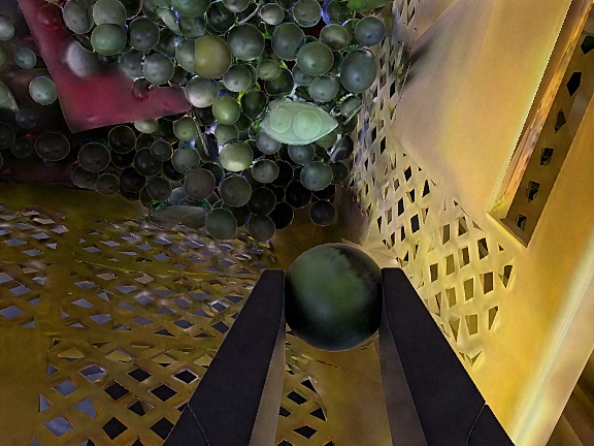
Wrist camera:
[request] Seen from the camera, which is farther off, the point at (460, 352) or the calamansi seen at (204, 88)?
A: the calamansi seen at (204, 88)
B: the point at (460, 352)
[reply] A
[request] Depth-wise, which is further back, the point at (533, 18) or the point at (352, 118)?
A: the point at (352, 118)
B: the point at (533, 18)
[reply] A
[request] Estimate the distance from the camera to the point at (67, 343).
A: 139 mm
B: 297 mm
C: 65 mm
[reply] B
